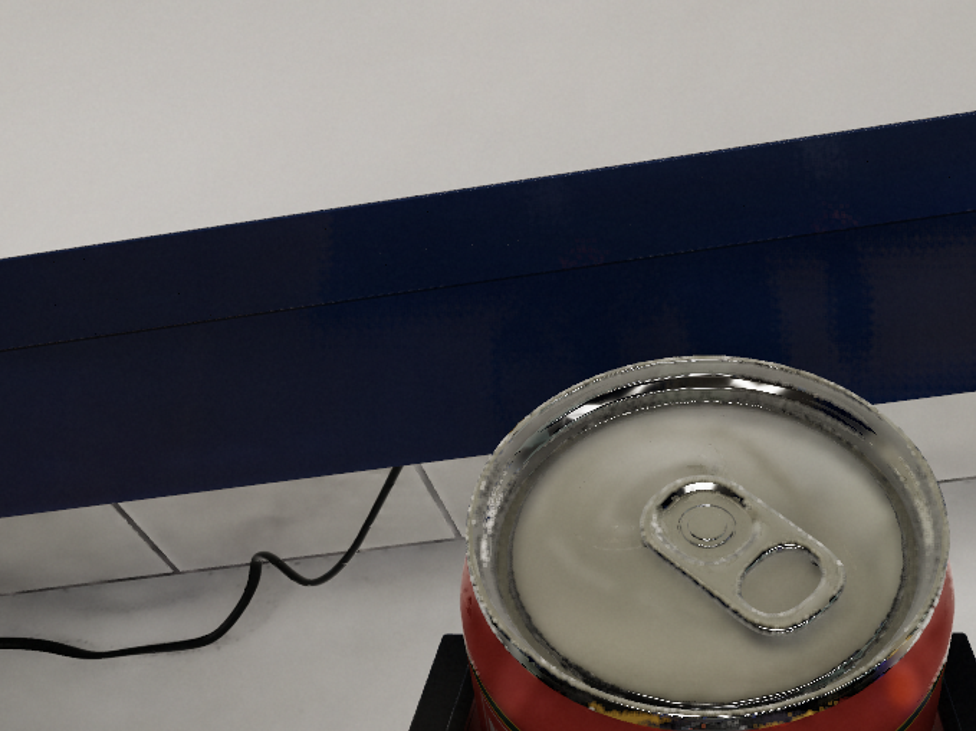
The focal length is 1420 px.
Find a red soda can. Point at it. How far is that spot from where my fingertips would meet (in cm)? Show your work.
Where the fingertips would meet: at (706, 680), depth ~ 19.8 cm
Red soda can: at (651, 570), depth ~ 15.6 cm
Forward = object depth - fingertip depth = 15.6 - 19.8 = -4.2 cm
Right of the fingertips ~ -0.7 cm
Down from the fingertips ~ -2.1 cm
Straight-line distance = sqrt(forward**2 + right**2 + down**2) = sqrt((-4.2)**2 + (-0.7)**2 + (-2.1)**2) = 4.7 cm
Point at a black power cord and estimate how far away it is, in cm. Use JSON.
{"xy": [210, 638], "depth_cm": 89.3}
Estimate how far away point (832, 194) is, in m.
0.23
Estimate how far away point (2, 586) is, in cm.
98.8
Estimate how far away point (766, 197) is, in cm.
22.5
